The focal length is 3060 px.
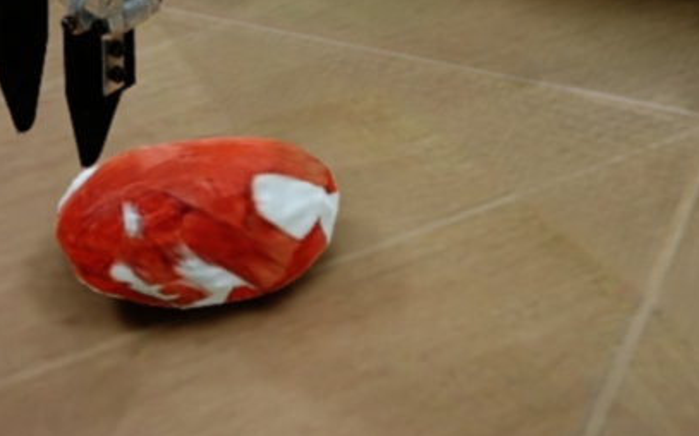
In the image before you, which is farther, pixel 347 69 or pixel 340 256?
pixel 347 69

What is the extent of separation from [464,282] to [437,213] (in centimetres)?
3.7

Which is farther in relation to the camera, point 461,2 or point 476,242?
point 461,2

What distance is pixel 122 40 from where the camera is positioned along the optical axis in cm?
98.9

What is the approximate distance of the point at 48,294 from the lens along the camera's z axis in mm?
1097

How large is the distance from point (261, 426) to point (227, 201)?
0.08 m

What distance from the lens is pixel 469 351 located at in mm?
1066

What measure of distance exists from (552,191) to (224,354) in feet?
0.47

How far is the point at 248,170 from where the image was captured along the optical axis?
1.07 metres

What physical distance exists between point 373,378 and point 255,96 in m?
0.16

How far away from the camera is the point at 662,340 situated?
106.6 cm

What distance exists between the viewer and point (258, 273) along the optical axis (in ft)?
3.52

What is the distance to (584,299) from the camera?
1082 millimetres

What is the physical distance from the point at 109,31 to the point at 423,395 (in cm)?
17.9

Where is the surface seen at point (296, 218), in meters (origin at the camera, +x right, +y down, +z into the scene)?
(-0.019, 0.000, 1.075)

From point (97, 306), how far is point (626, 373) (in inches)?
7.49

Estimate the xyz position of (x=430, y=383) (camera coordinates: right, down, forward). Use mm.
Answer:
(28, 57, 1056)

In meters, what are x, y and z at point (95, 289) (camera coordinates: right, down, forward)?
(-0.089, 0.025, 1.076)

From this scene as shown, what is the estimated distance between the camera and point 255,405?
105.2cm

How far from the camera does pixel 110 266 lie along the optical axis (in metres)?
1.06

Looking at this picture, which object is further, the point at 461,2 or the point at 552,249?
the point at 461,2
